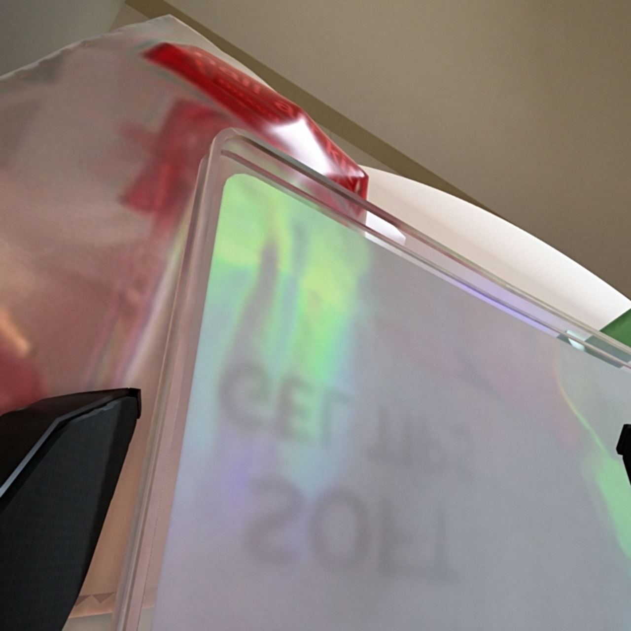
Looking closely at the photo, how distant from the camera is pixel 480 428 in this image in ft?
0.47

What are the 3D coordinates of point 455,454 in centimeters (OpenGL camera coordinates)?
(3.1, -3.1, -13.6)

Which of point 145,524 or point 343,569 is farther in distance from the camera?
point 343,569

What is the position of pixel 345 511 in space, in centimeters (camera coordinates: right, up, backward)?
(0.5, -3.6, -11.2)

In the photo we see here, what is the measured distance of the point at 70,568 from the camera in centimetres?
8.2

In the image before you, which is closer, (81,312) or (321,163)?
(81,312)

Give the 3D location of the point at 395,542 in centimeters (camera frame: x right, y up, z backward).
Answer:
(1.5, -4.3, -11.7)

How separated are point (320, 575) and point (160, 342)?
49 millimetres

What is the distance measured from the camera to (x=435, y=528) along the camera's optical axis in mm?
125

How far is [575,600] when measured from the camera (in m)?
0.15

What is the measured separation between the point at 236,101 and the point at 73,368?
72mm

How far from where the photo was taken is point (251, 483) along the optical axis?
0.10 meters

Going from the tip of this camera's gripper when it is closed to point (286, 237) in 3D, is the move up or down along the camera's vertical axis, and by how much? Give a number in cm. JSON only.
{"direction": "up", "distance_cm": 3.3}

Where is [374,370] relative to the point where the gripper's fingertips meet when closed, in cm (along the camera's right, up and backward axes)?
(0.0, 0.7, -1.9)

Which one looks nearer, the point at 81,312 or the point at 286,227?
the point at 81,312

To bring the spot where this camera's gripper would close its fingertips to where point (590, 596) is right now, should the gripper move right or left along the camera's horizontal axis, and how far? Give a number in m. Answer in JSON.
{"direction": "right", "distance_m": 0.056}

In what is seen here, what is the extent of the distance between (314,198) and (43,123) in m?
0.06

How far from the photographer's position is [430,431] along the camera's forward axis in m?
0.13

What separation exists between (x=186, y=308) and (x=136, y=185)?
32mm

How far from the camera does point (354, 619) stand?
4.21 inches

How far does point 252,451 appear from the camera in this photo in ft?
0.34

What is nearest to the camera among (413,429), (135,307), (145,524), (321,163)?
(145,524)

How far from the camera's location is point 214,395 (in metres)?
0.10

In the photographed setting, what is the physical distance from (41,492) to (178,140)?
7.6 centimetres

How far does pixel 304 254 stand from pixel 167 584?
6.5cm

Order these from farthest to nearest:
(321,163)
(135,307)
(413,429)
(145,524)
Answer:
1. (321,163)
2. (413,429)
3. (135,307)
4. (145,524)

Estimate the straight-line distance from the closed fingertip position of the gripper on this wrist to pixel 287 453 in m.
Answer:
0.02
